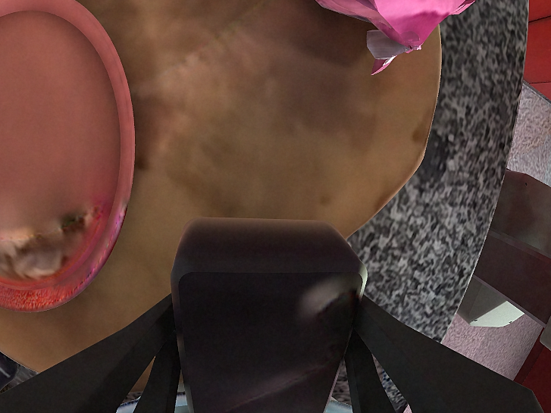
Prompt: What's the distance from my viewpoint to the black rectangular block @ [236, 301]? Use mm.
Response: 81 millimeters.

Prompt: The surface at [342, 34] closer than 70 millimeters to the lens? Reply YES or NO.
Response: NO.

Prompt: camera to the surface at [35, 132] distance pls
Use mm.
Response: 126 millimeters.

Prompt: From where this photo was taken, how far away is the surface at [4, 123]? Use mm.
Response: 122 millimeters.

